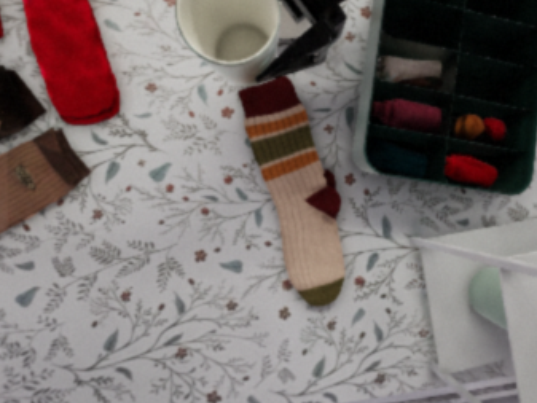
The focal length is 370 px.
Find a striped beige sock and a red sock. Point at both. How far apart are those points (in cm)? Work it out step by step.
Striped beige sock: at (286, 126), depth ≈ 52.3 cm
Red sock: at (72, 62), depth ≈ 48.0 cm
Difference in the image plane ≈ 28.2 cm
Depth difference = 52.3 − 48.0 = 4.3 cm
Straight-line distance = √(difference in the image plane² + depth difference²) = √(28.2² + 4.3²) = 28.5 cm
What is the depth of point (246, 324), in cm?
51.9
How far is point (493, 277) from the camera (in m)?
0.495
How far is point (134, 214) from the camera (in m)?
0.498
